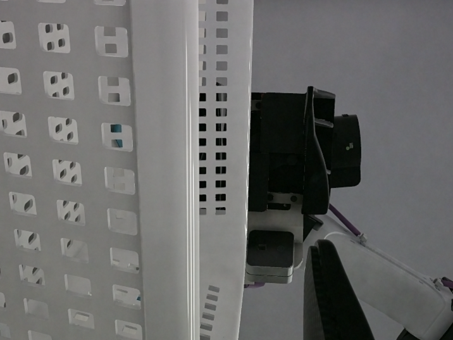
Ignoring sideways offset, the surface at (65, 135) is ahead of the fingertips along the tool axis by 20 centimetres.
Distance from the fingertips to the surface at (128, 217): 27 centimetres.
To be in line with the surface at (65, 135), the fingertips should slide 8 centimetres to the left.
